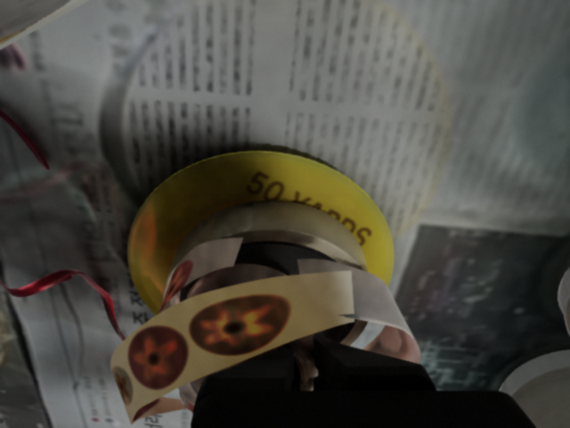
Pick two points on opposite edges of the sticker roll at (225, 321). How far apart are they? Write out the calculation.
Real span ≈ 9.3 cm
Opposite edges: (122, 341), (389, 291)
Span in pixels = √((389 − 122)² + (341 − 291)²) = 272 px
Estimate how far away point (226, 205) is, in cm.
18.8
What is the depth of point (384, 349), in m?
0.186
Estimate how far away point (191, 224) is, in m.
0.194
